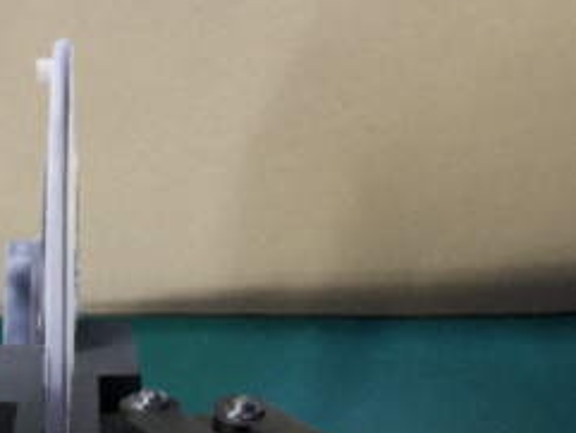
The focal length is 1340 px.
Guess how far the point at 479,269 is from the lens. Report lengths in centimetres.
27.8cm
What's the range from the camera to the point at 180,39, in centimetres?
37.1cm
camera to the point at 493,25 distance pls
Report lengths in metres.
0.303m
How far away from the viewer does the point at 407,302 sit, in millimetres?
285mm
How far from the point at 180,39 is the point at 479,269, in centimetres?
13.0cm
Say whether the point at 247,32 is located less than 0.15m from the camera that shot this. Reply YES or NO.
NO
